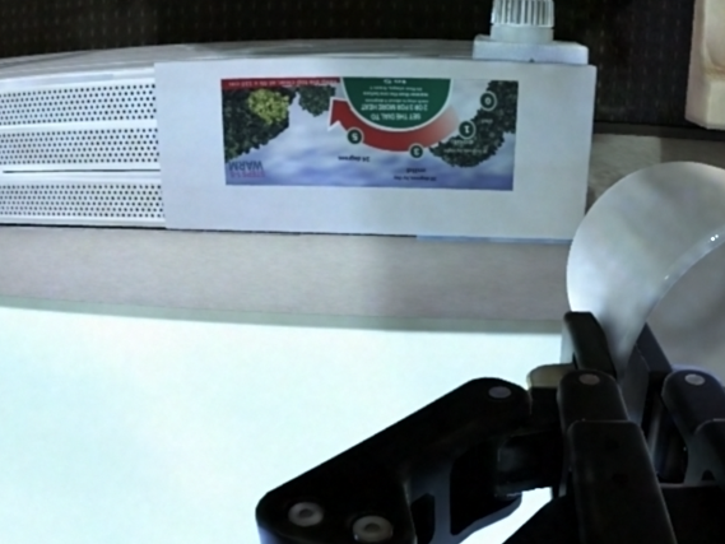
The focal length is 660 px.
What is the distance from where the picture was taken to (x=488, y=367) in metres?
0.299

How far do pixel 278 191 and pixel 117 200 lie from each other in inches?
5.08

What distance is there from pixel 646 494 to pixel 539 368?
0.059 metres

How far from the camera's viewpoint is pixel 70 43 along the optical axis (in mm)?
1028

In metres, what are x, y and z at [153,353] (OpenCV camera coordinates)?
(-0.105, 0.041, 0.320)

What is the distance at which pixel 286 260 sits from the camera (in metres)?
0.423

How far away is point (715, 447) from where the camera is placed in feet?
0.300

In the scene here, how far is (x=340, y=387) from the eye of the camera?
0.312 meters

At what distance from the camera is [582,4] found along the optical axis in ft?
2.973

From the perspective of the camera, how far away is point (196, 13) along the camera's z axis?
0.986 metres

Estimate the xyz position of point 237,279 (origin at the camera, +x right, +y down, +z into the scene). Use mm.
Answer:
(-75, 5, 394)

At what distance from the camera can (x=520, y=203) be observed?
43.6 centimetres

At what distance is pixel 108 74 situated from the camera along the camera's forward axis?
44.1 centimetres

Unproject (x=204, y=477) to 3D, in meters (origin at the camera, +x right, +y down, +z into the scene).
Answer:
(-0.089, 0.112, 0.346)
